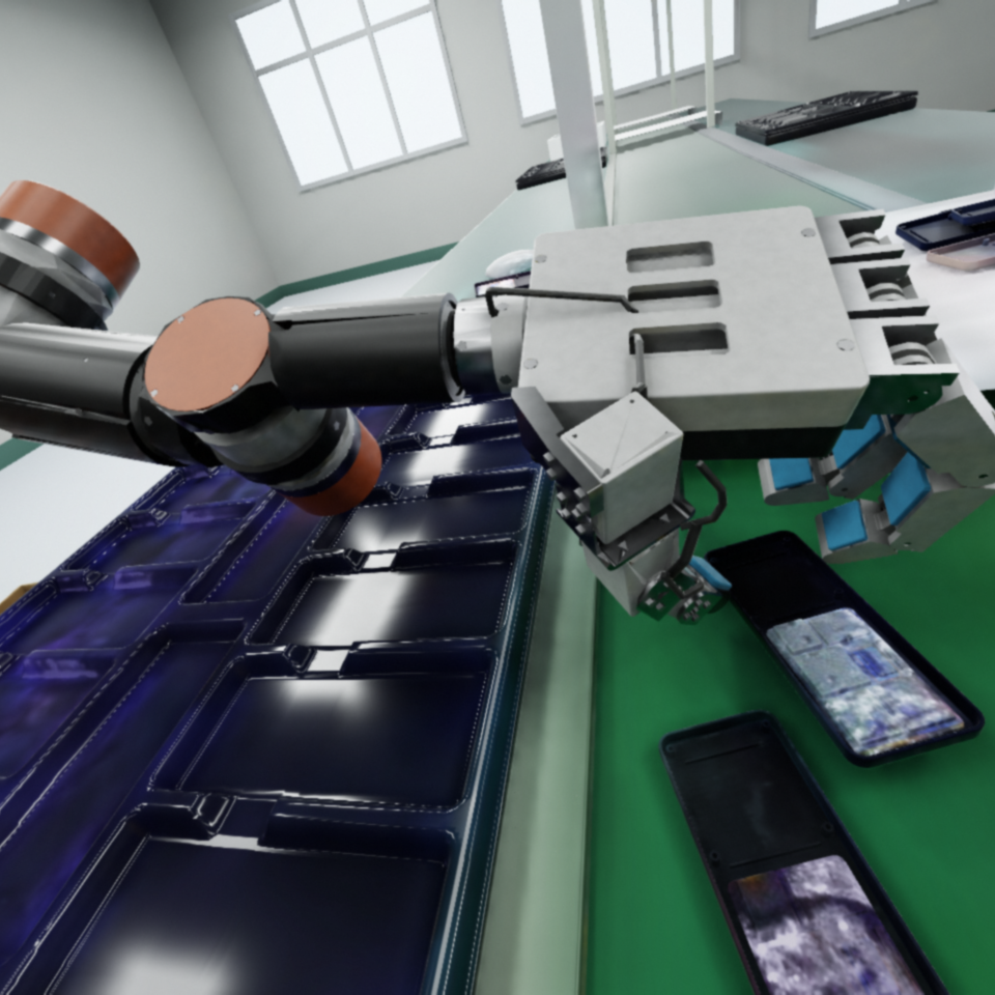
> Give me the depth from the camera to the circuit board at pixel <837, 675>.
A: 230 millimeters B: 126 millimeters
A: 230 millimeters
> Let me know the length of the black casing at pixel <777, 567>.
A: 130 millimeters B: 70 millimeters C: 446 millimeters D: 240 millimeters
A: 130 millimeters
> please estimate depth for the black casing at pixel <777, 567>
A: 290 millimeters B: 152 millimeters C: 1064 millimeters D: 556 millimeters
A: 290 millimeters
